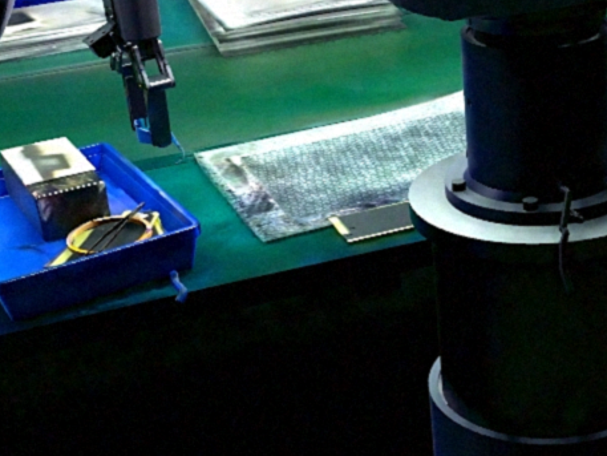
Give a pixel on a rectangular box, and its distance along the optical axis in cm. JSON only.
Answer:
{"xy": [36, 170], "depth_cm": 136.6}

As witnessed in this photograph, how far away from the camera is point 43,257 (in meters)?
1.29

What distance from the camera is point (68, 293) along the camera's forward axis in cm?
121.5

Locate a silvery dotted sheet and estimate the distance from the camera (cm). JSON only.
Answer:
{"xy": [294, 174], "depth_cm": 146.3}

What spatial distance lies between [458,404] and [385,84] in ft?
2.91

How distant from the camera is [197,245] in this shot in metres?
1.32

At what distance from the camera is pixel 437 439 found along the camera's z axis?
94.6 cm

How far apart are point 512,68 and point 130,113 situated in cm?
72.0

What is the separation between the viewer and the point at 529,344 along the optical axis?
85.0cm

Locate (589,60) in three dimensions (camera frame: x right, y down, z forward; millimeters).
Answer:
(182, -107, 803)

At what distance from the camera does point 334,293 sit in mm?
2835

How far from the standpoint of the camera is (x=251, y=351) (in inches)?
103.77

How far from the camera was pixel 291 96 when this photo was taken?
1.74 meters

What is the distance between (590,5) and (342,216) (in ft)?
1.95

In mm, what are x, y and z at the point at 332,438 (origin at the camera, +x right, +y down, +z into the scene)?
(53, 382, 2311)
